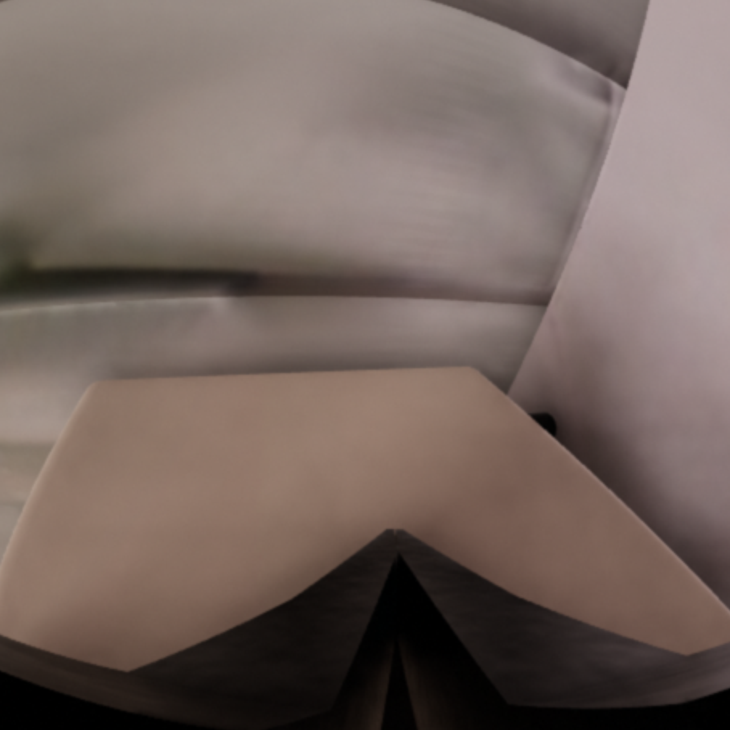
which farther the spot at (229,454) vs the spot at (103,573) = The spot at (229,454)
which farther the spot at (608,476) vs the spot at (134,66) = The spot at (608,476)
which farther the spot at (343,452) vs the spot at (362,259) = The spot at (362,259)
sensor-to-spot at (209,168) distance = 4 inches
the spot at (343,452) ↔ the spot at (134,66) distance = 5 inches
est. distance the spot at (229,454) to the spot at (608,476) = 6 inches
